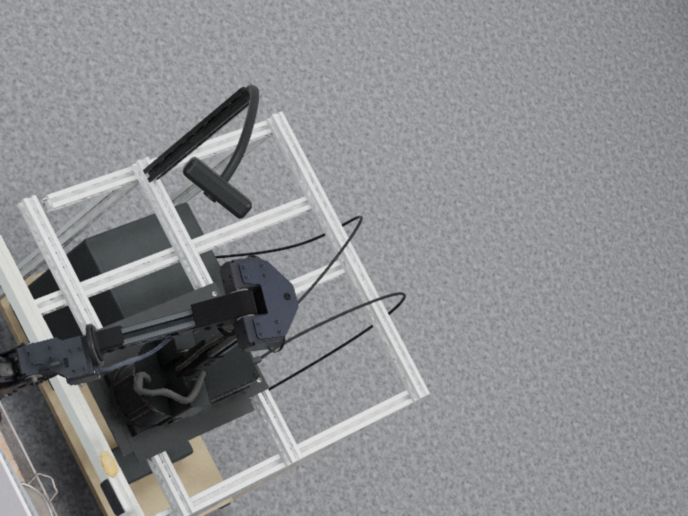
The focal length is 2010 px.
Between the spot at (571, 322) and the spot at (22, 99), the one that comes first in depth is the spot at (22, 99).
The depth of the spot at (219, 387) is 2.59 meters.
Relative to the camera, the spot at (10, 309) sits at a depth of 3.14 meters.
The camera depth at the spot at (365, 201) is 3.77 meters.
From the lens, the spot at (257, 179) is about 3.64 meters away.
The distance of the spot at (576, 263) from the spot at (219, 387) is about 1.58 meters.
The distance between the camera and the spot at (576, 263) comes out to 4.02 meters.
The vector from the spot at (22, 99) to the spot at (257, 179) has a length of 0.47 meters.
